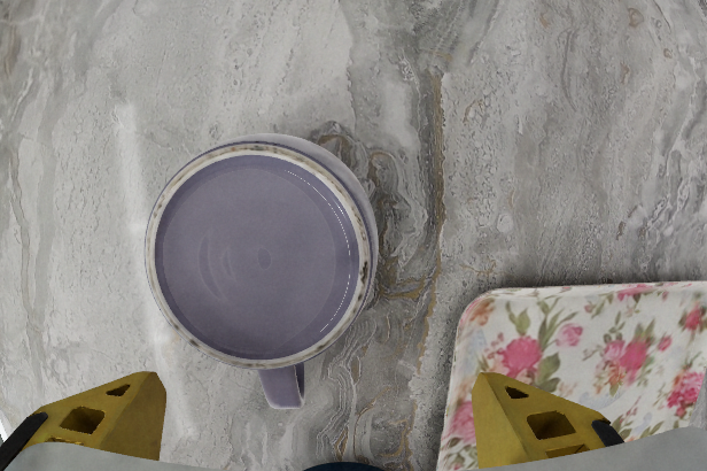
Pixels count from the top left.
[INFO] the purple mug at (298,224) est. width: 7.3cm
